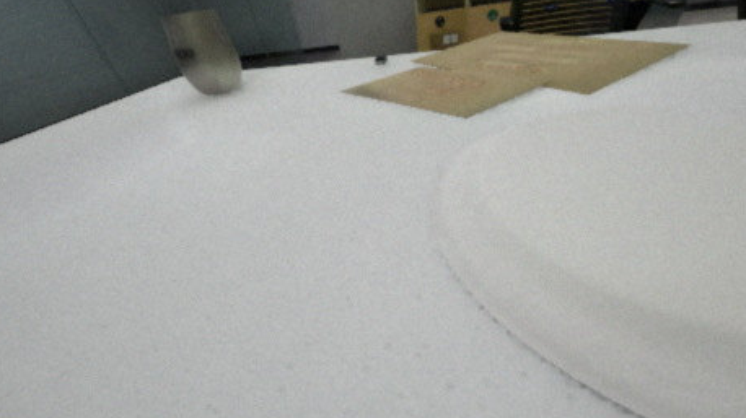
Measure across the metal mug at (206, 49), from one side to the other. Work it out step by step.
Physical size ≈ 8.4 cm
Opposite edges: (176, 61), (231, 41)
Apparent size = √((231 − 176)² + (61 − 41)²) = 59 px
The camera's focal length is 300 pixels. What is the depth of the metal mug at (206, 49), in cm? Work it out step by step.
Depth = focal length × physical size ÷ apparent size = 300 × 8.4 ÷ 59 = 42.7 cm
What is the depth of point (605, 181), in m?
0.143
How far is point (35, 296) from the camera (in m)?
0.160
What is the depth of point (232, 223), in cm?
18.9
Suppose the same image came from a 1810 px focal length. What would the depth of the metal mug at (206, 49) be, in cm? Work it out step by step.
Depth = focal length × physical size ÷ apparent size = 1810 × 8.4 ÷ 59 = 257.7 cm
